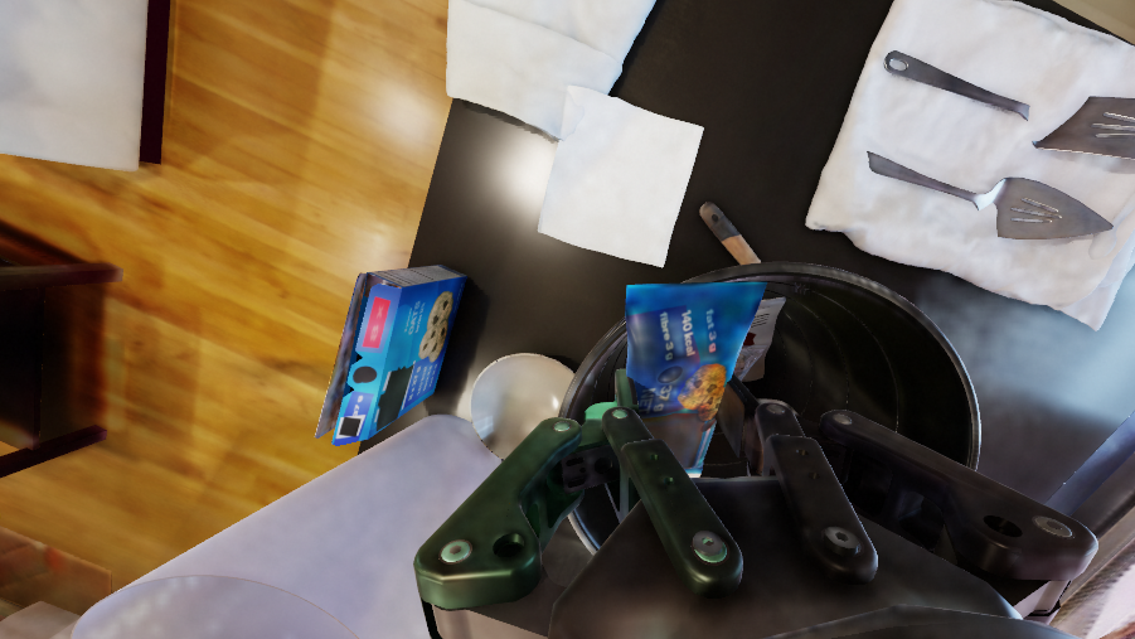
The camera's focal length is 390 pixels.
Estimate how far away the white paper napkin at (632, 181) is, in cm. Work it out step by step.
True size ~ 16.0 cm
Edges: (554, 158), (683, 197)
Apparent size = sqrt((683 - 554)**2 + (197 - 158)**2) = 135 px
Distance from the camera = focal length * true size / apparent size = 390 * 16.0 / 135 = 46.2 cm
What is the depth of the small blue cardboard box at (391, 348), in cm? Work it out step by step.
True size ~ 20.2 cm
Edges: (365, 439), (415, 267)
Apparent size = sqrt((415 - 365)**2 + (439 - 267)**2) = 179 px
Distance from the camera = focal length * true size / apparent size = 390 * 20.2 / 179 = 44.0 cm
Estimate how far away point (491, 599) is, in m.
0.072
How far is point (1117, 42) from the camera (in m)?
0.388
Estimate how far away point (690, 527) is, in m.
0.075
